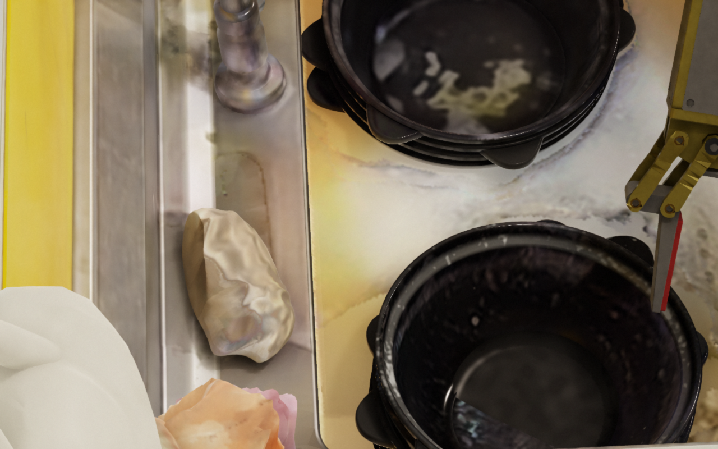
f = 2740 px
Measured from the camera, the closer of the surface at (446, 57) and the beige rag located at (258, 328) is the beige rag located at (258, 328).
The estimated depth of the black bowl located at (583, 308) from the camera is 5.6 ft.
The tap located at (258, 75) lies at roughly 5.2 ft from the camera.
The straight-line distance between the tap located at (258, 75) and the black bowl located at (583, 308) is 0.9 ft.
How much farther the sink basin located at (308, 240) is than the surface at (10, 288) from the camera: 2.4 ft.
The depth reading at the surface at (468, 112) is 6.0 ft.
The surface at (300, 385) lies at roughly 4.9 ft from the camera.
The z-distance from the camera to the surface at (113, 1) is 4.9 ft.
